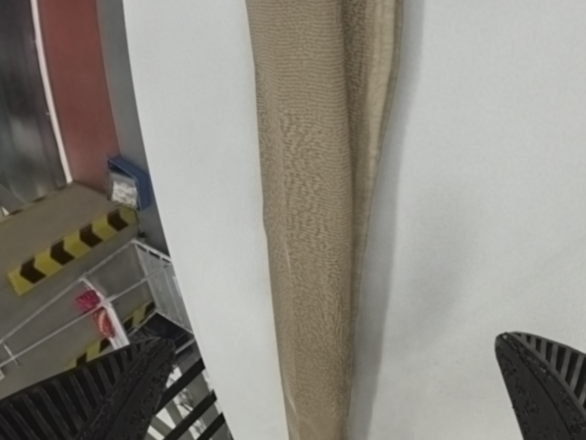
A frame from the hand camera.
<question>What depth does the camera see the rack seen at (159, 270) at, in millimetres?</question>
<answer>1902 millimetres</answer>
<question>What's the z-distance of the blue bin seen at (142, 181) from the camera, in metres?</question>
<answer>1.894 metres</answer>
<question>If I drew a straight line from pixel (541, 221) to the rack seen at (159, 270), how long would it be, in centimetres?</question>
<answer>190.0 centimetres</answer>
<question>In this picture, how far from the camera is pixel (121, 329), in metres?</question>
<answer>1.820 metres</answer>
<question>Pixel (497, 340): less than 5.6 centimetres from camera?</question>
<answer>no</answer>
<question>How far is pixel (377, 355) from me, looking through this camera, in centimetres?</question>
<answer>30.8 centimetres</answer>
